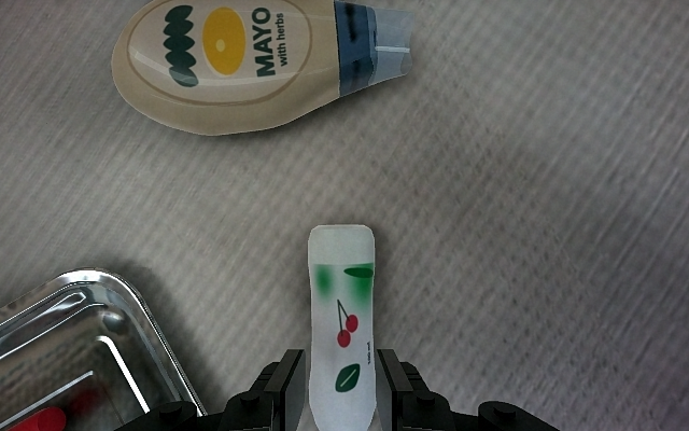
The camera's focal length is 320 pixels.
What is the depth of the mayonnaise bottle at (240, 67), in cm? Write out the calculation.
Real size ≈ 14.8 cm
Edges: (111, 67), (410, 67)
Apparent size = 410 - 111 = 299 px
Distance = focal length · real size / apparent size = 320 · 14.8 / 299 = 15.8 cm
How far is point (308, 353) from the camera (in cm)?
18.9
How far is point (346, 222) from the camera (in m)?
0.19
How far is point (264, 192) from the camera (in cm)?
19.5
